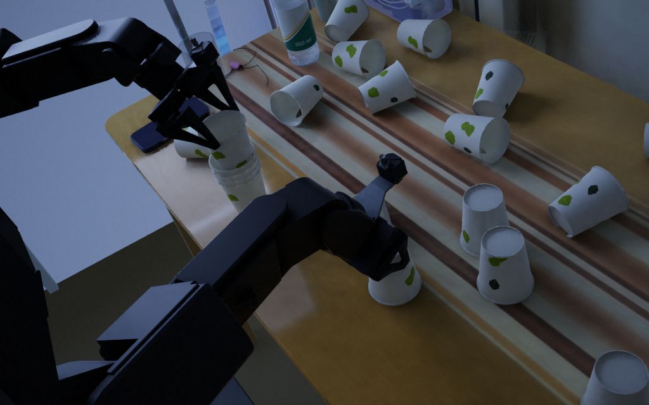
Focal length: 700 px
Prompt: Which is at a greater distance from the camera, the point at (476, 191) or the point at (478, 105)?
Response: The point at (478, 105)

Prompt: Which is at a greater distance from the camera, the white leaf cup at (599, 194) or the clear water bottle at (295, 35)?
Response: The clear water bottle

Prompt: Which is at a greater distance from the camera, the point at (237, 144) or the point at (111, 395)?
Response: The point at (237, 144)

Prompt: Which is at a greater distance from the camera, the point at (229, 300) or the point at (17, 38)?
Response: The point at (17, 38)

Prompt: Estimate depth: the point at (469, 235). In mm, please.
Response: Approximately 946 mm

